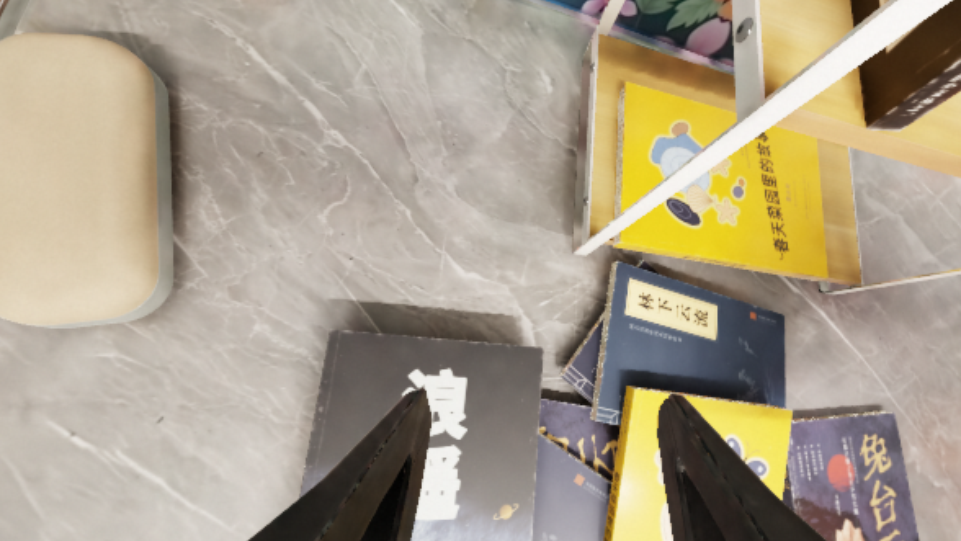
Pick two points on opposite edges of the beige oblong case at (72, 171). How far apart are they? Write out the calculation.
Physical size ≈ 17.5 cm
Edges: (72, 34), (72, 328)
Size in pixels = 328 − 34 = 294 px
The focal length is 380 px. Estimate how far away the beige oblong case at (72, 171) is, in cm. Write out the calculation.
Distance = focal length × physical size ÷ size in pixels = 380 × 17.5 ÷ 294 = 22.6 cm
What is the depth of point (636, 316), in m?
0.310
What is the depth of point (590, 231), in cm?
30.3
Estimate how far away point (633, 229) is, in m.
0.299
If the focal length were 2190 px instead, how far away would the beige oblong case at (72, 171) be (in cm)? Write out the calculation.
Distance = focal length × physical size ÷ size in pixels = 2190 × 17.5 ÷ 294 = 130.4 cm
